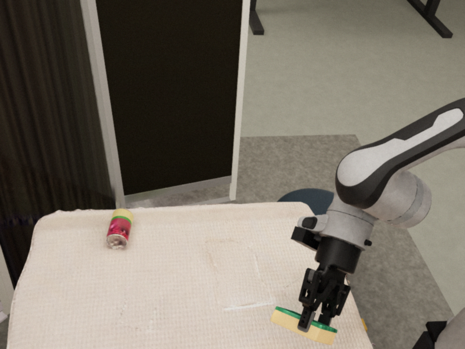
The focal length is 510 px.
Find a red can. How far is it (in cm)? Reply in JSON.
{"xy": [119, 222], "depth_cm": 121.4}
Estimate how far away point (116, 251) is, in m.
1.219
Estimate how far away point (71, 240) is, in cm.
123.1
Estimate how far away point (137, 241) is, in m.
1.250
